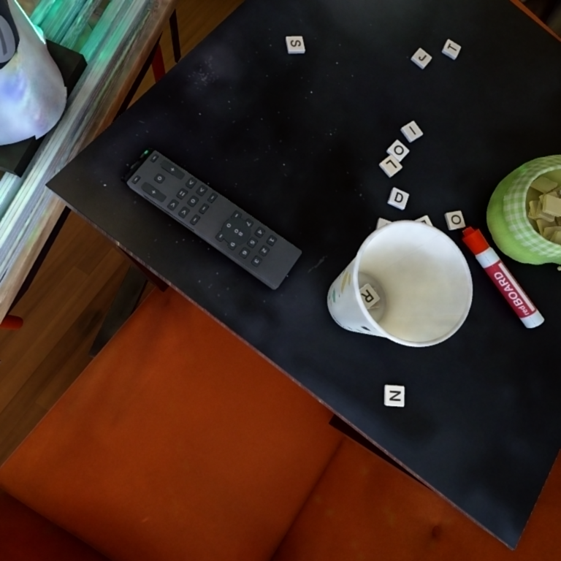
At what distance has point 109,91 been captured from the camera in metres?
0.49

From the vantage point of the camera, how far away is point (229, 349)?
2.489 feet

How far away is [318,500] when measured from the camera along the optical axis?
71.1 cm

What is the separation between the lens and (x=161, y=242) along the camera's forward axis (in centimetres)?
33.6

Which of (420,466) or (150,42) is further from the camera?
(150,42)

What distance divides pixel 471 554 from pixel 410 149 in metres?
0.52

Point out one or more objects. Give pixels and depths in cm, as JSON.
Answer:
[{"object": "dark grey remote control", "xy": [161, 189], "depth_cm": 32.8}, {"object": "white patterned cup", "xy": [410, 291], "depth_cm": 32.2}, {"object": "tile", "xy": [548, 202], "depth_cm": 36.4}]

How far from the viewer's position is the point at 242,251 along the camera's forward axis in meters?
0.32

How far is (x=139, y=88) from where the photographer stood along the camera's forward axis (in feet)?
4.36

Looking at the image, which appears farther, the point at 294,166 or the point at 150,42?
the point at 150,42

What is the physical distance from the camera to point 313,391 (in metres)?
0.34

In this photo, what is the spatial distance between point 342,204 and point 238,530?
663 millimetres

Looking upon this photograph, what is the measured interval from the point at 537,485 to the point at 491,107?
41.3 cm

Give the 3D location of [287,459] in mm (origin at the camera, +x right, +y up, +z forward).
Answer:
(14, -364, 742)

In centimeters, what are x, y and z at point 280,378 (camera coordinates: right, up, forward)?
(-0.1, -20.6, 77.0)

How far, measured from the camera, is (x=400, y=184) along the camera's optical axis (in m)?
0.39

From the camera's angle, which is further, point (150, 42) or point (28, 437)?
point (28, 437)

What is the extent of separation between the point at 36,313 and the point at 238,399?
0.78 meters
